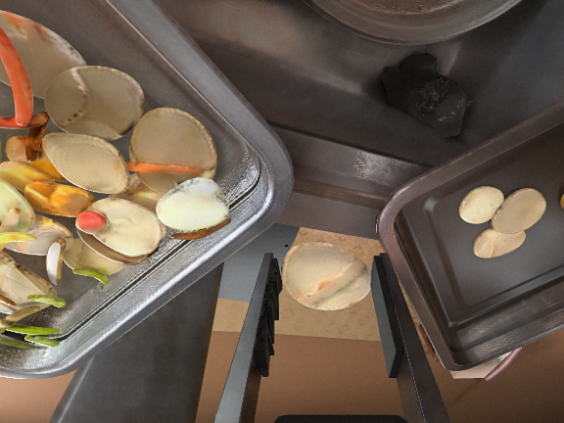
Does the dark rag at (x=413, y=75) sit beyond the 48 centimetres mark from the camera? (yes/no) no
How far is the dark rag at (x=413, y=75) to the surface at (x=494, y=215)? 25.2 centimetres
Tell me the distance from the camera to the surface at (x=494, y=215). 21.1 centimetres
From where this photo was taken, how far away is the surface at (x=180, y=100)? 16.7 centimetres
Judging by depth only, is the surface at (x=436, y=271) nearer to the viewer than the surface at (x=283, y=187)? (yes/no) no
